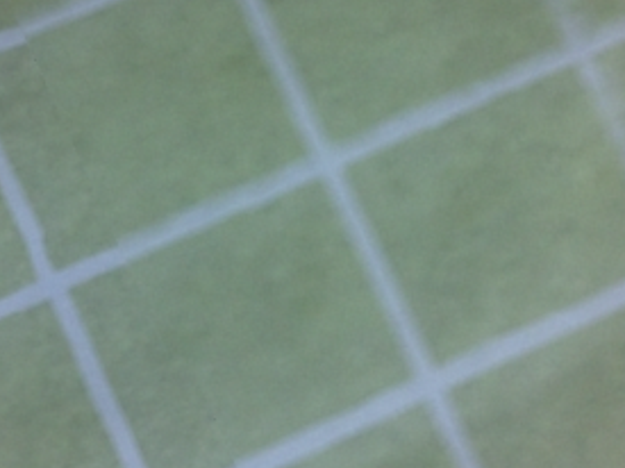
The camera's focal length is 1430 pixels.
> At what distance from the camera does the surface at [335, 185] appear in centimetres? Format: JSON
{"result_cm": 22.9}
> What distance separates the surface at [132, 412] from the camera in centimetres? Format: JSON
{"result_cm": 21.9}
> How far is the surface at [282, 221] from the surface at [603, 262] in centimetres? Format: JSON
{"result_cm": 5.2}
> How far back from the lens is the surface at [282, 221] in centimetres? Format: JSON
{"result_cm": 22.7}
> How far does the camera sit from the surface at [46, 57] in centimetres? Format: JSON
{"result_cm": 22.4}
